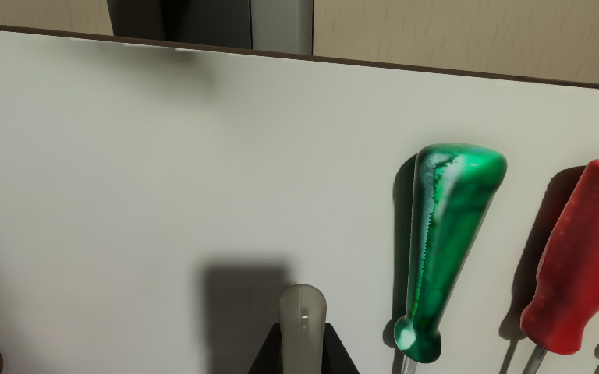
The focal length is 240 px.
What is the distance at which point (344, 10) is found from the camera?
710mm

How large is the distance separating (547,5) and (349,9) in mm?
573

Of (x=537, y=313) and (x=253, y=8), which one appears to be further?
(x=253, y=8)

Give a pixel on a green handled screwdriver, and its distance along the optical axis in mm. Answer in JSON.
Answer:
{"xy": [440, 235], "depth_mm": 84}

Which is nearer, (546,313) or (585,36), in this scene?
(546,313)

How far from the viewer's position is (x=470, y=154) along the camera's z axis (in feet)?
0.24

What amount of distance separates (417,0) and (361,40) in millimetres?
184

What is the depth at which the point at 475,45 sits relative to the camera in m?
0.74

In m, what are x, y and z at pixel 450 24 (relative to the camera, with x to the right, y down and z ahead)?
(0.447, -0.482, 0.720)

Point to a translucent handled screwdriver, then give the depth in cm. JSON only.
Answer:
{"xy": [297, 344], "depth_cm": 7.2}

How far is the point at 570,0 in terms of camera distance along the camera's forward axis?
0.70m

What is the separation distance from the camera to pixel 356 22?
2.359ft

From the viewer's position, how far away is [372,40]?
734 mm

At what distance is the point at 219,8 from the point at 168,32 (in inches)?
5.02

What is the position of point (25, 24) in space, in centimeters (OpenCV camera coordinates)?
(-81.6, -48.4, 72.4)

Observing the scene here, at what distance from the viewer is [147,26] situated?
0.55 metres

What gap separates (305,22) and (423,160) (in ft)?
1.97

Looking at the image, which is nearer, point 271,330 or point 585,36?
point 271,330

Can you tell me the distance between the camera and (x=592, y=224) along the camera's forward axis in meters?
0.09
